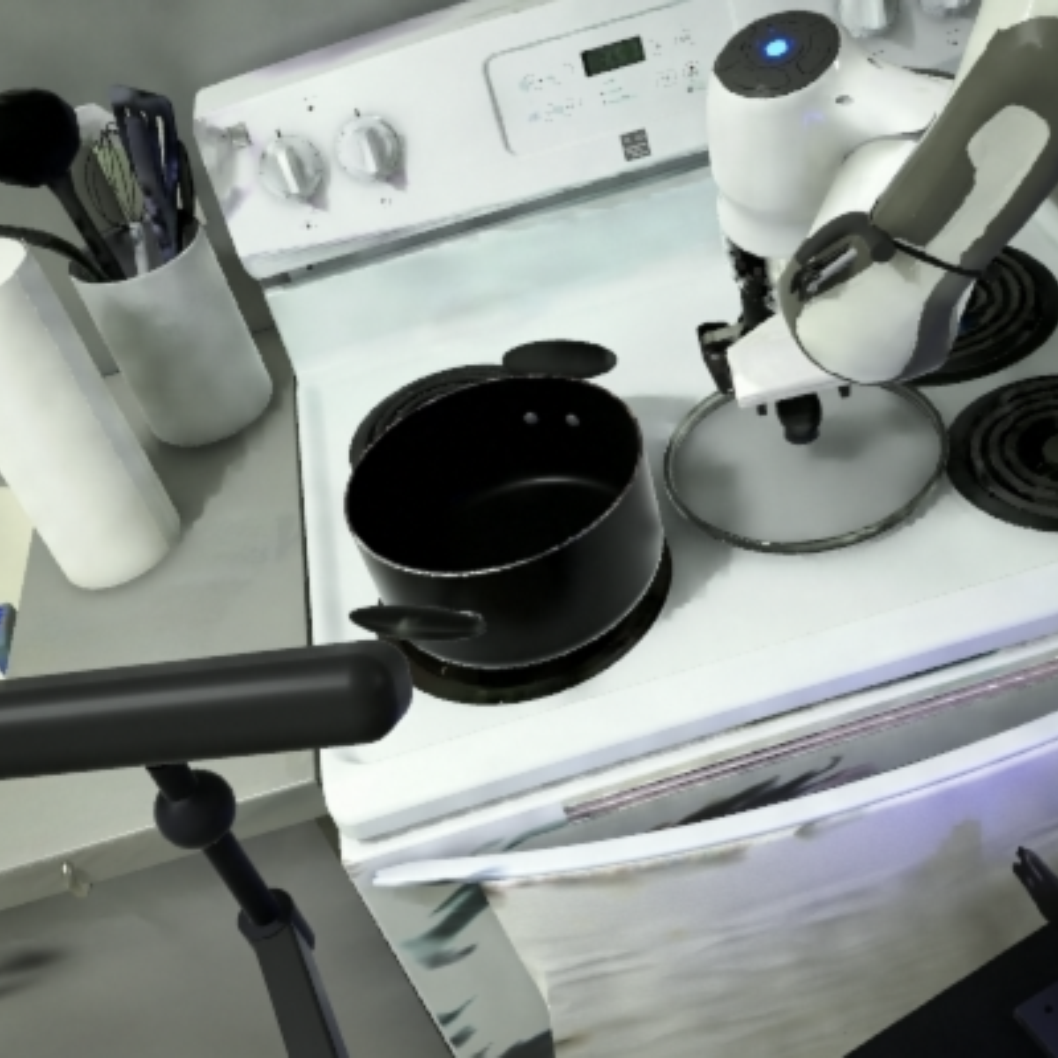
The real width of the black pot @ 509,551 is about 9.1 inches.
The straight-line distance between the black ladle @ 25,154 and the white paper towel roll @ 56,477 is 11.6 inches.
